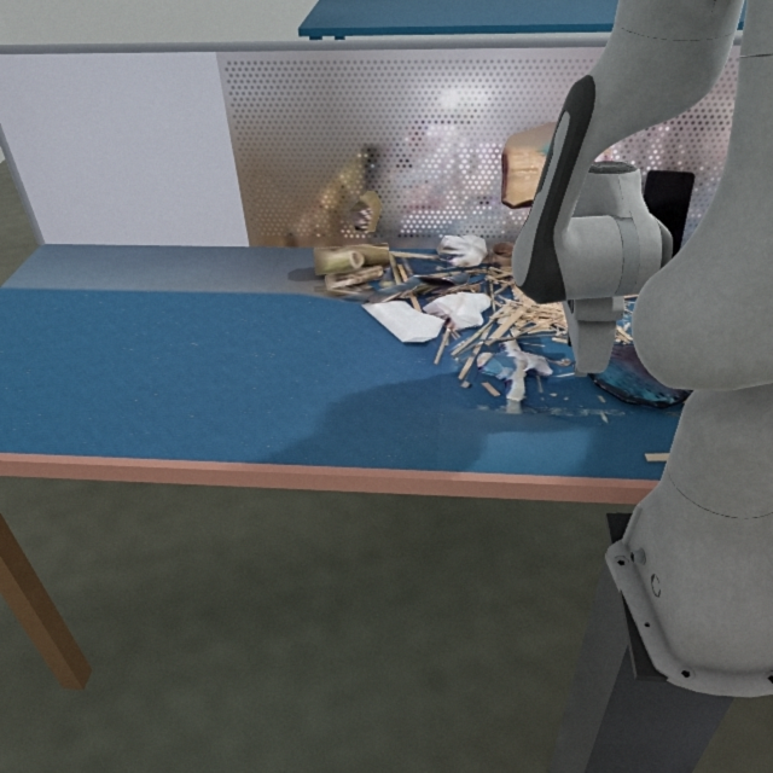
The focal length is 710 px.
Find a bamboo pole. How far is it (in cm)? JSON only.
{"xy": [348, 280], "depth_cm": 125.5}
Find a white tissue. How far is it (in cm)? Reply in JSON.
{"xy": [457, 249], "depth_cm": 130.6}
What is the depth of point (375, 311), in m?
1.190
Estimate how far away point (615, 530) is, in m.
0.819
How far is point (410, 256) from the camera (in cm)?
133.8
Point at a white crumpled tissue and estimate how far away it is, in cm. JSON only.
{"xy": [455, 304], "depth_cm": 117.0}
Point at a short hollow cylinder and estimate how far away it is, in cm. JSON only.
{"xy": [336, 257], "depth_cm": 126.9}
